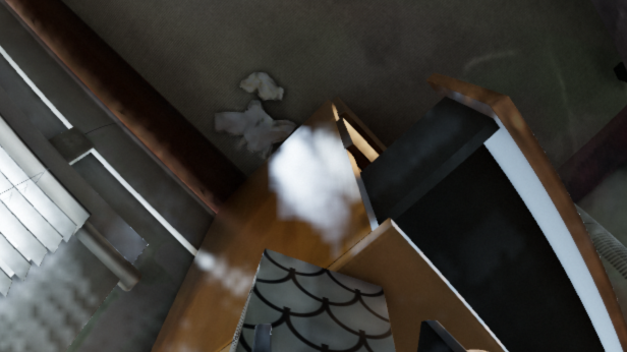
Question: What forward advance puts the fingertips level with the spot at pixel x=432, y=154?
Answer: 23 cm

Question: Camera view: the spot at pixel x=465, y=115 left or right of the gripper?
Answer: Right

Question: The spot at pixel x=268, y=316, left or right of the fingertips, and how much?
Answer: 4 cm to the left

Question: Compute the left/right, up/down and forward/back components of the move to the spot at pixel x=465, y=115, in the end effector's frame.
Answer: 17 cm to the right, then 13 cm up, then 23 cm forward

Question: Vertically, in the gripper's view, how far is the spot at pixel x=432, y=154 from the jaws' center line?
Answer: 9 cm up

